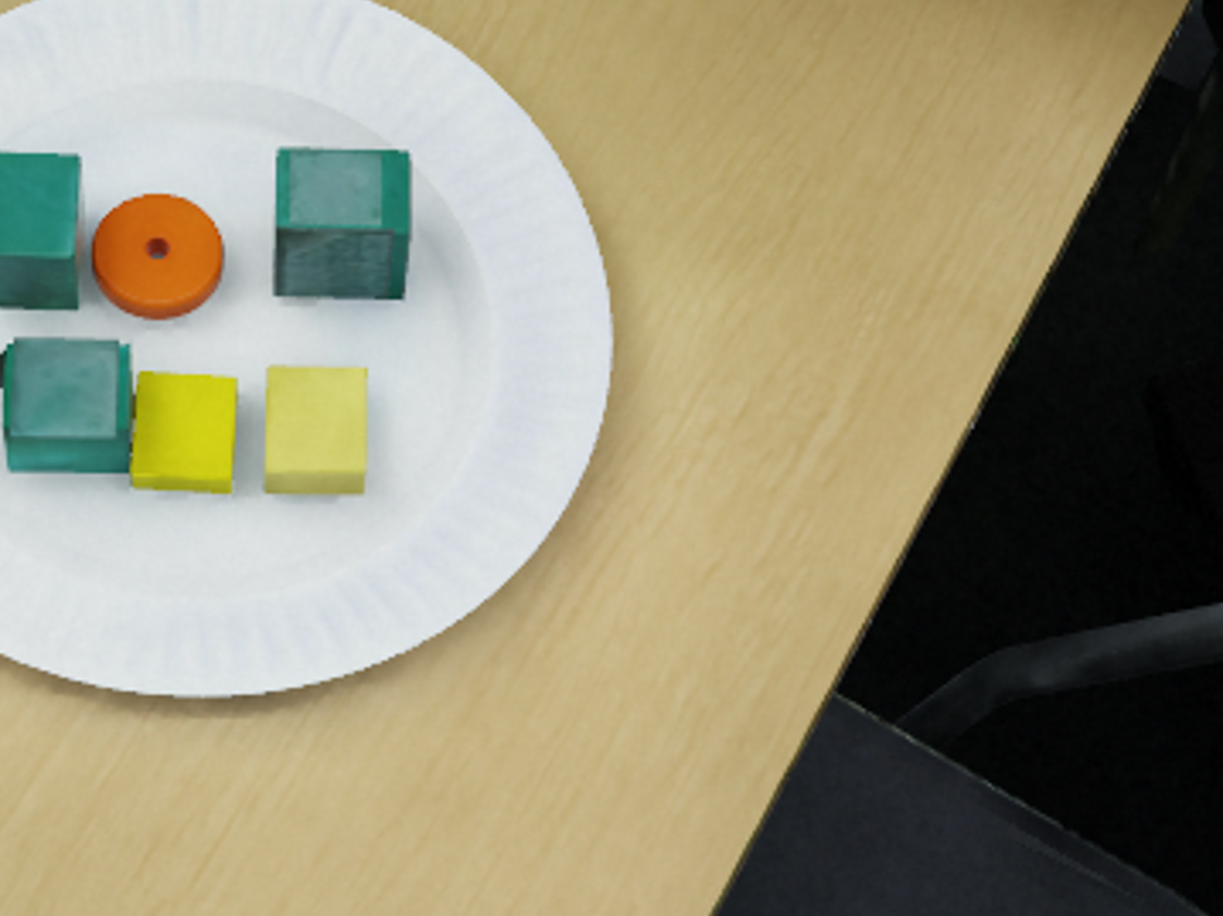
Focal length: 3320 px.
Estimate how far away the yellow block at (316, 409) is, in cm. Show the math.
Actual size ≈ 3.6 cm
Edges: (314, 492), (318, 364)
Size in pixels = √((318 - 314)² + (492 - 364)²) = 128 px
Depth = focal length · actual size / size in pixels = 3320 · 3.6 / 128 = 93.4 cm
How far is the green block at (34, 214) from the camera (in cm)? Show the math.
Actual size ≈ 4.4 cm
Edges: (34, 153), (34, 309)
Size in pixels = 309 - 153 = 156 px
Depth = focal length · actual size / size in pixels = 3320 · 4.4 / 156 = 93.6 cm
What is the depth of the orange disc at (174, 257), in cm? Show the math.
Actual size ≈ 3.6 cm
Edges: (92, 257), (223, 257)
Size in pixels = 223 - 92 = 131 px
Depth = focal length · actual size / size in pixels = 3320 · 3.6 / 131 = 91.2 cm
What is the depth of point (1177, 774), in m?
2.00
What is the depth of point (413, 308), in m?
0.94
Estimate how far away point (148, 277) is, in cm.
92.3
